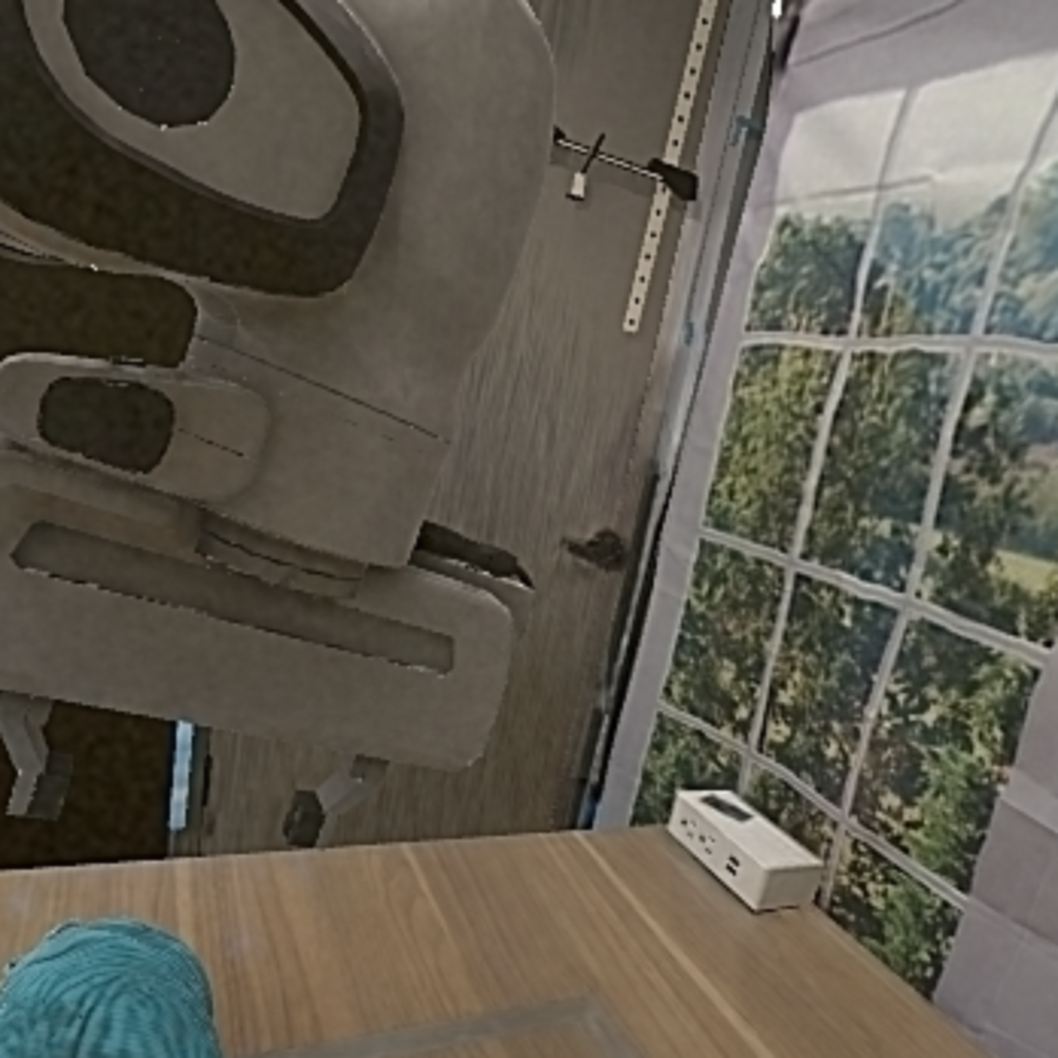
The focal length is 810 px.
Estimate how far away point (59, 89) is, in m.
0.16
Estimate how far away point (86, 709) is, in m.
1.67
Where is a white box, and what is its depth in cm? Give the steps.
Pixel: (788, 883)
Endpoints: (675, 797), (806, 902)
Apparent size = sqrt((806 - 675)**2 + (902 - 797)**2) = 168 px
Actual size ~ 15.4 cm
Depth = focal length * actual size / apparent size = 810 * 15.4 / 168 = 74.2 cm
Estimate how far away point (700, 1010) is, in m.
0.57
